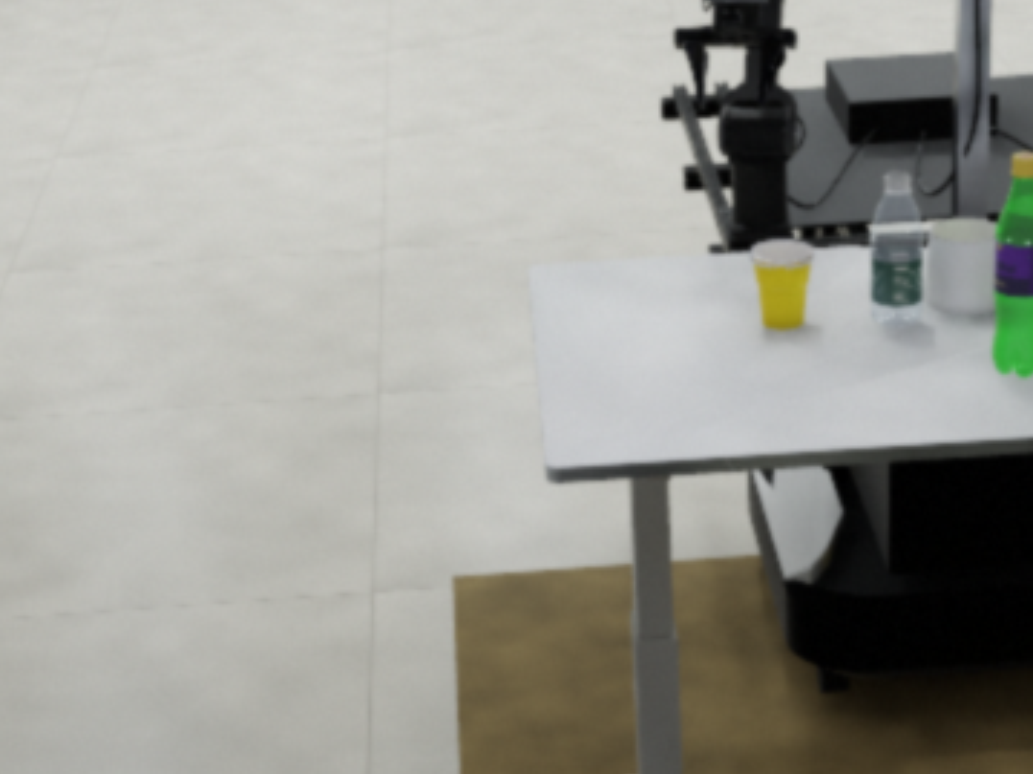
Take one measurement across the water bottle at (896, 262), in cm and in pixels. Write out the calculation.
Actual size ≈ 17.6 cm
Edge pixels: (896, 172), (896, 325)
Size in pixels = 325 − 172 = 153 px
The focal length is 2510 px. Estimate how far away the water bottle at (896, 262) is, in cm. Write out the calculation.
Depth = focal length × actual size ÷ size in pixels = 2510 × 17.6 ÷ 153 = 288.7 cm
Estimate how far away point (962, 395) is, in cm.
269.5
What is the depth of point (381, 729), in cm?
358.3
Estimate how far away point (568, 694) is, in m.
3.649
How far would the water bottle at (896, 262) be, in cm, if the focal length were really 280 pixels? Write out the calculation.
Depth = focal length × actual size ÷ size in pixels = 280 × 17.6 ÷ 153 = 32.2 cm
